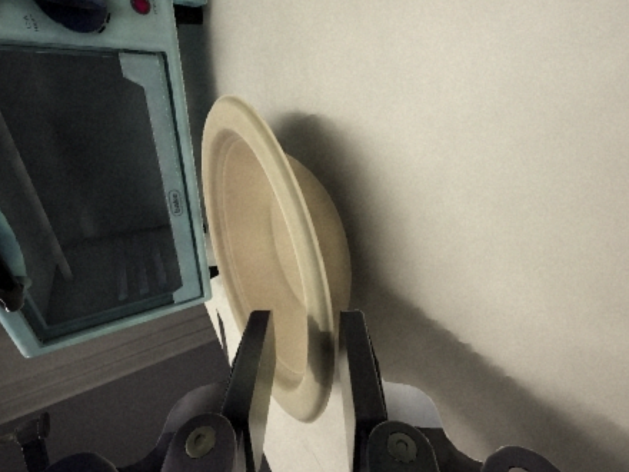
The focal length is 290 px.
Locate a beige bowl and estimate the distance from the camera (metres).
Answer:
[252,205], 0.200 metres

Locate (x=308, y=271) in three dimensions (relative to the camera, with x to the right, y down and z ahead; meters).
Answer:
(-0.002, 0.011, 0.088)

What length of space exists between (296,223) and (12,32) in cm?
23.2

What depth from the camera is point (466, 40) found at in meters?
0.068

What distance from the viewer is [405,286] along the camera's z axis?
0.106 m

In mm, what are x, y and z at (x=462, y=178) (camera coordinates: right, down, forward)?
(40, -16, 78)

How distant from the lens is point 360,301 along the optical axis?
0.435ft

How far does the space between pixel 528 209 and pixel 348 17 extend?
0.087 meters

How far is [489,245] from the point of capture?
76mm

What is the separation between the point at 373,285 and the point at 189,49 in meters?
0.328

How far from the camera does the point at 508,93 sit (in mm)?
64

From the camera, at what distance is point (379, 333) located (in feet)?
0.414

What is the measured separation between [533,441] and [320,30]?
15.2 cm

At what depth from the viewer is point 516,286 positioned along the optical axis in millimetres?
72

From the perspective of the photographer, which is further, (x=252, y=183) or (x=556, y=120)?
(x=252, y=183)

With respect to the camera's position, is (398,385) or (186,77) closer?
(398,385)

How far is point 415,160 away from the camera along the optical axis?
8.9 centimetres

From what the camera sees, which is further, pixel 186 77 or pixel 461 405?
pixel 186 77
